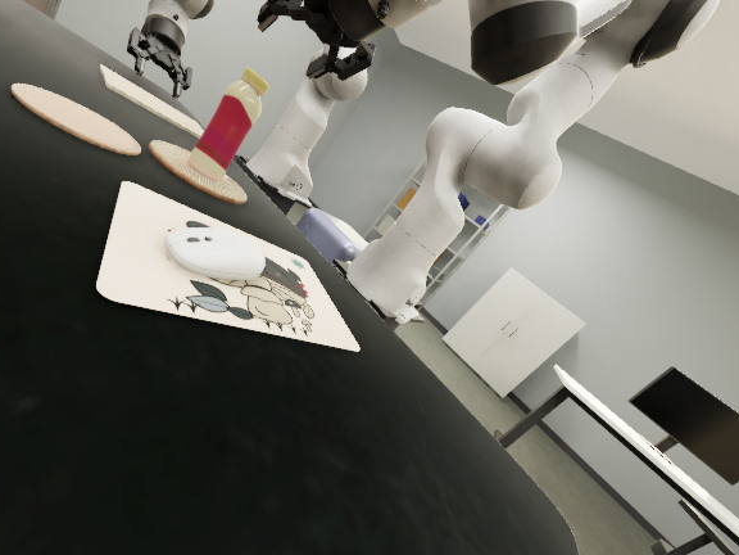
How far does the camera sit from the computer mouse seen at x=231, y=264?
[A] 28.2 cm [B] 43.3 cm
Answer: [A]
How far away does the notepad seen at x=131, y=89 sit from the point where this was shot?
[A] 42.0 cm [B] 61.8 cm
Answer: [B]
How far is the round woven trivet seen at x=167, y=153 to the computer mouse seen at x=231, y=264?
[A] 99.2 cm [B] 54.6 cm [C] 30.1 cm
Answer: [C]
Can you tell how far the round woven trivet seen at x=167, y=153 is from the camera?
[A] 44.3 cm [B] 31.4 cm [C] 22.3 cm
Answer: [A]
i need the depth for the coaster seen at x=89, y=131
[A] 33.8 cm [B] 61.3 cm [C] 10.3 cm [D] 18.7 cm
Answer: [A]
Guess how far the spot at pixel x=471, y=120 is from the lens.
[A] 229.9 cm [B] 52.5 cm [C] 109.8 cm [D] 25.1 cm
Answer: [B]
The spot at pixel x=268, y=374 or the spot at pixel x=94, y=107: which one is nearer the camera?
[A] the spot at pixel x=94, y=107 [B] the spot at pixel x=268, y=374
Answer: [B]
